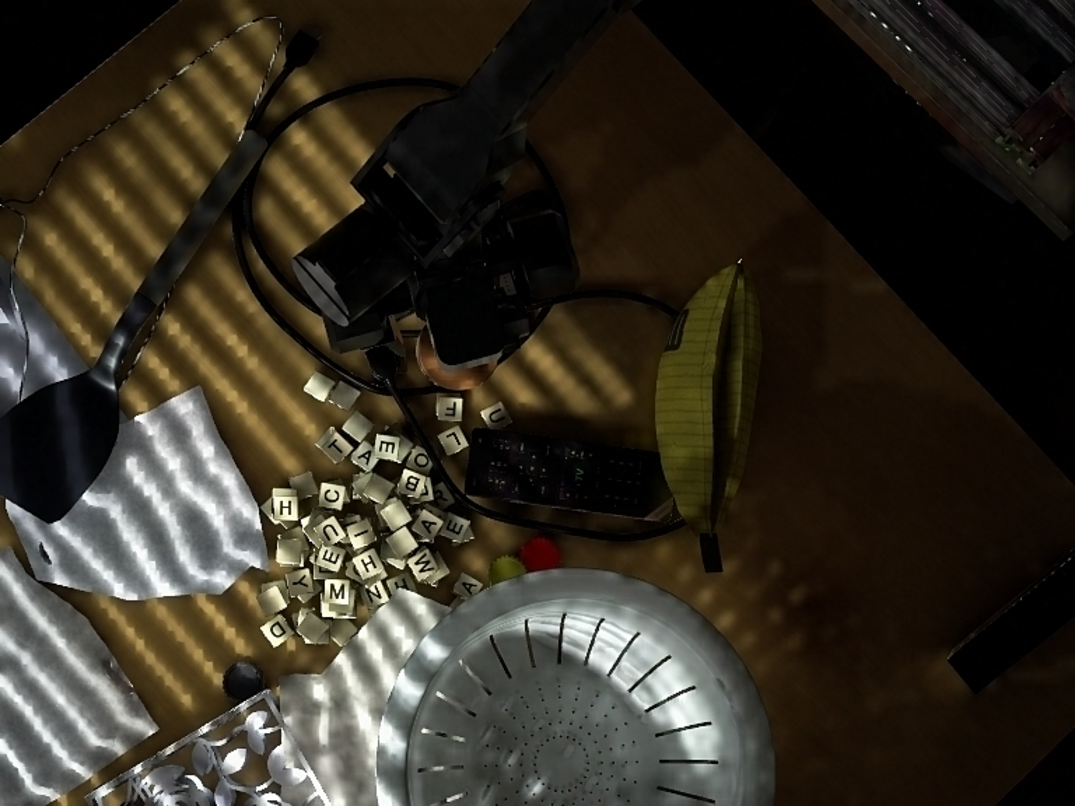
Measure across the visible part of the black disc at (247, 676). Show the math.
Real size ≈ 3.1 cm
Edge pixels: (224, 691), (260, 669)
Size in pixels = √((260 - 224)² + (691 - 669)²) = 42 px
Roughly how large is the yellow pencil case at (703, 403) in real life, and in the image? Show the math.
Real size ≈ 19.8 cm
Edge pixels: (687, 523), (723, 268)
Size in pixels = √((723 - 687)² + (523 - 268)²) = 258 px
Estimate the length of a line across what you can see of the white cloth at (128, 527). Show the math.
Real size ≈ 17.3 cm
Edge pixels: (33, 573), (241, 474)
Size in pixels = √((241 - 33)² + (573 - 474)²) = 230 px
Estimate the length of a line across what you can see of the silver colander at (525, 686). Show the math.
Real size ≈ 24.5 cm
Edge pixels: (393, 686), (757, 686)
Size in pixels = 757 - 393 = 364 px
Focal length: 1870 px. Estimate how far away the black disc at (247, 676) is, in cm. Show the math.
Depth = focal length · real size / size in pixels = 1870 · 3.1 / 42 = 138.0 cm
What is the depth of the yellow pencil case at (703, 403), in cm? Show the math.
Depth = focal length · real size / size in pixels = 1870 · 19.8 / 258 = 143.5 cm
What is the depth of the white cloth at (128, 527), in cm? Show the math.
Depth = focal length · real size / size in pixels = 1870 · 17.3 / 230 = 140.7 cm
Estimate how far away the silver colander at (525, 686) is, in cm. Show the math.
Depth = focal length · real size / size in pixels = 1870 · 24.5 / 364 = 125.9 cm
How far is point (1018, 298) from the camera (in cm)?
228.7
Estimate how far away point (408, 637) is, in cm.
142.0
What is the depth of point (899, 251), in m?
2.287
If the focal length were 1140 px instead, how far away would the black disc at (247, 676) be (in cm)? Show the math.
Depth = focal length · real size / size in pixels = 1140 · 3.1 / 42 = 84.1 cm
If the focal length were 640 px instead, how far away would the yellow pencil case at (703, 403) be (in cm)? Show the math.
Depth = focal length · real size / size in pixels = 640 · 19.8 / 258 = 49.1 cm
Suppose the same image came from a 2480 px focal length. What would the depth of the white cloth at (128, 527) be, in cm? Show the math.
Depth = focal length · real size / size in pixels = 2480 · 17.3 / 230 = 186.5 cm
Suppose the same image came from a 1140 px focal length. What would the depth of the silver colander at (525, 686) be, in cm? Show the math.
Depth = focal length · real size / size in pixels = 1140 · 24.5 / 364 = 76.7 cm
